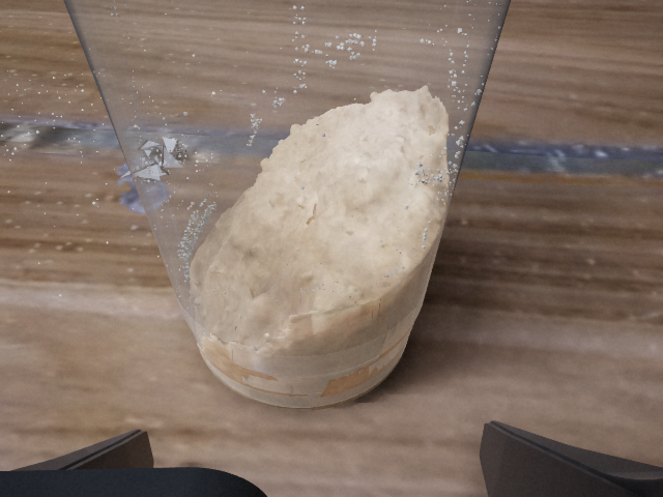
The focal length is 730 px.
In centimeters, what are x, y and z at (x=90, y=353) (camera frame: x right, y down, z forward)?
(-6.6, 2.9, 20.0)

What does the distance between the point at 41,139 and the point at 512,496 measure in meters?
0.213

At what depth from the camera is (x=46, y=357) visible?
0.199m

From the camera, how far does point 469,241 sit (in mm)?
232

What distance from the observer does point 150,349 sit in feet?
0.660

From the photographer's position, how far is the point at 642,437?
0.182 meters

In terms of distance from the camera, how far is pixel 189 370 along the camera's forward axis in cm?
19.6

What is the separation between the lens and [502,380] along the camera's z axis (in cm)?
19.4

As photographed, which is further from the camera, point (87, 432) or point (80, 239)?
point (80, 239)

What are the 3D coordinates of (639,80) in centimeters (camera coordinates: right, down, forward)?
(12.8, -7.0, 30.2)

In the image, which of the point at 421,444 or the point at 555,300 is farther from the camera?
the point at 555,300

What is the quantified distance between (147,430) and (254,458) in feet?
0.093

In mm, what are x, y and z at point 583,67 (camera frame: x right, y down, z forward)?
(107, -77, 309)

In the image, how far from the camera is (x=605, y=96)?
293mm

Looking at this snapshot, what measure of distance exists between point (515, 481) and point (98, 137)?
0.658 feet

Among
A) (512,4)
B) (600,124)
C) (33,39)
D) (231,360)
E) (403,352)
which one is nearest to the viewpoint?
(231,360)

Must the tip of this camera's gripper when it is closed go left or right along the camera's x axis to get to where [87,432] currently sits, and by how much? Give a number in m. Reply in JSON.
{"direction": "left", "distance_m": 0.058}

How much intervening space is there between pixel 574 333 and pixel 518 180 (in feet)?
0.224

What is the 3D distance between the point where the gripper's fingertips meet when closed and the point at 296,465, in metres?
0.017

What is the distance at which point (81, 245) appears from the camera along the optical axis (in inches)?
9.08

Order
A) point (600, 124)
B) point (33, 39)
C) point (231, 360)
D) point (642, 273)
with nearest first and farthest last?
point (231, 360) → point (642, 273) → point (600, 124) → point (33, 39)

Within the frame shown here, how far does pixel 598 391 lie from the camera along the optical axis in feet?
0.629

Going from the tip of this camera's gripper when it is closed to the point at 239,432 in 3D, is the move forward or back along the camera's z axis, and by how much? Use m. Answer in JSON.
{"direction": "forward", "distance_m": 0.020}

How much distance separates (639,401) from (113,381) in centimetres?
13.8

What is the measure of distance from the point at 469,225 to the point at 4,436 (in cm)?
14.9

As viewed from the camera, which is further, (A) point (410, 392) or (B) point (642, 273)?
(B) point (642, 273)

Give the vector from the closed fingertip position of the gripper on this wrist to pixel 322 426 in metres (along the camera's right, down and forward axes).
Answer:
(0.001, 0.002, 0.021)
